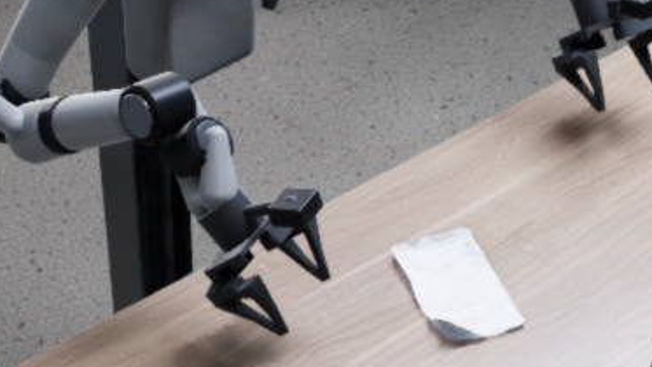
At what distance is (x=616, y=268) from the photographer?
1.655 meters

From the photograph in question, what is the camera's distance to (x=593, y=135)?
1.834 m

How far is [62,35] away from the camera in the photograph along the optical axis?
5.192ft

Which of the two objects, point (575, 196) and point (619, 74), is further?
point (619, 74)

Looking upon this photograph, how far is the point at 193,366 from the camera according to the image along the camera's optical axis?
1.513 metres

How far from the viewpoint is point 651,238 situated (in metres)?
1.695

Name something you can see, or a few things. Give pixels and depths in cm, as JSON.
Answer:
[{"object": "crumpled white sheet", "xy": [471, 289], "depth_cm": 161.5}]

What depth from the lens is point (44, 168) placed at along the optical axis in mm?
3121

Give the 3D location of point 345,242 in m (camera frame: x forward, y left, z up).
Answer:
(1.668, -0.023, -0.070)

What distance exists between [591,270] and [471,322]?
0.172 meters

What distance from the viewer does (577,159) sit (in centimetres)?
179.7

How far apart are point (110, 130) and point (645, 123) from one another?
2.462 feet

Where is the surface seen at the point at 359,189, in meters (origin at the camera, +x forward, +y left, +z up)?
(1.738, -0.041, -0.008)

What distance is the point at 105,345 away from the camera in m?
1.530

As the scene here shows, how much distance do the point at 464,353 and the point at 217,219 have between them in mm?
324

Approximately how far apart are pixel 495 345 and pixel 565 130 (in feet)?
1.296
